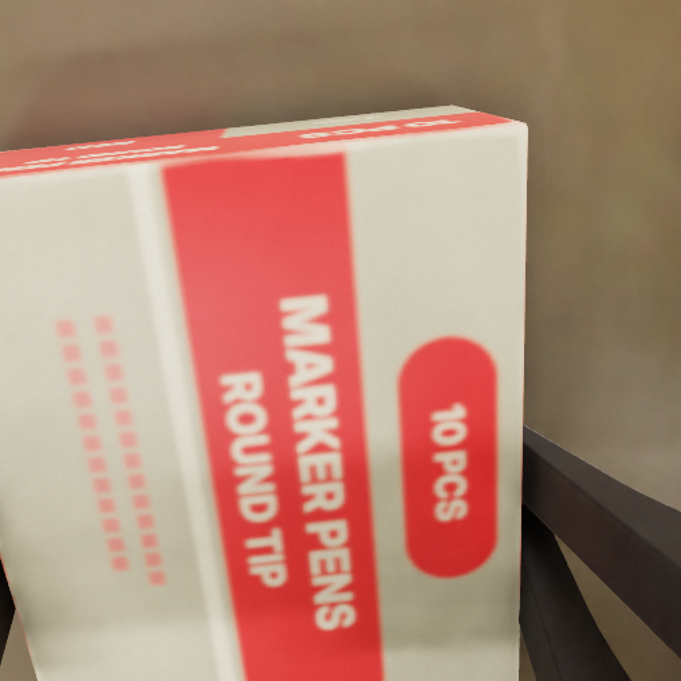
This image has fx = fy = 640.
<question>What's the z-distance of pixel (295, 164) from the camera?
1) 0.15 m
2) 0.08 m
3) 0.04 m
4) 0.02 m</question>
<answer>2) 0.08 m</answer>
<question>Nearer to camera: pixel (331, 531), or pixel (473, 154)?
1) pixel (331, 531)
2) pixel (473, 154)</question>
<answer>2) pixel (473, 154)</answer>
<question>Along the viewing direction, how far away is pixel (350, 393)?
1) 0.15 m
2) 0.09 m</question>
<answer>2) 0.09 m</answer>
